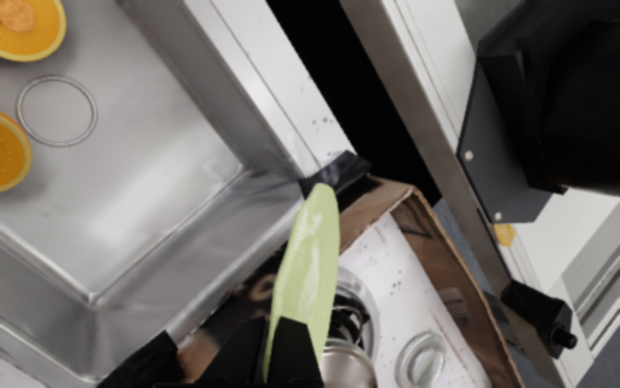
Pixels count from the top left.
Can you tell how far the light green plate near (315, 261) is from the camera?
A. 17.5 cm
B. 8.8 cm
A
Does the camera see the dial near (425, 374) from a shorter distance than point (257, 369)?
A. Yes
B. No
B
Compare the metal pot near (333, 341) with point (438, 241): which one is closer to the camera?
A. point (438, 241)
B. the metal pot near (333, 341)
B
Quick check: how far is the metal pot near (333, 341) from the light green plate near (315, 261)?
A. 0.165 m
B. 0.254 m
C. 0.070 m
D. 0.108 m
C
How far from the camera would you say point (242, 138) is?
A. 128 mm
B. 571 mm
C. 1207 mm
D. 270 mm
D
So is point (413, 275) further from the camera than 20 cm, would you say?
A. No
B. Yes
B
